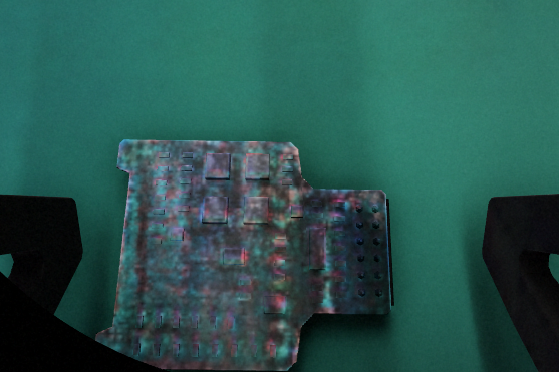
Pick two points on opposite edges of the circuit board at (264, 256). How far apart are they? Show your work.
Actual span ≈ 6.5 cm
Edge pixels: (120, 254), (392, 258)
Span in the image = sqrt((392 - 120)^2 + (258 - 254)^2) = 272 px
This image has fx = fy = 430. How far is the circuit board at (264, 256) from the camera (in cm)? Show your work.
Depth = focal length * actual span / span in the image = 430 * 6.5 / 272 = 10.3 cm
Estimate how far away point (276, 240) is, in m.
0.10
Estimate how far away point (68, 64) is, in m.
0.12
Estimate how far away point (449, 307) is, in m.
0.11
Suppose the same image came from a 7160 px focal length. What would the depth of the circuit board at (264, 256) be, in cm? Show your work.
Depth = focal length * actual span / span in the image = 7160 * 6.5 / 272 = 171.1 cm
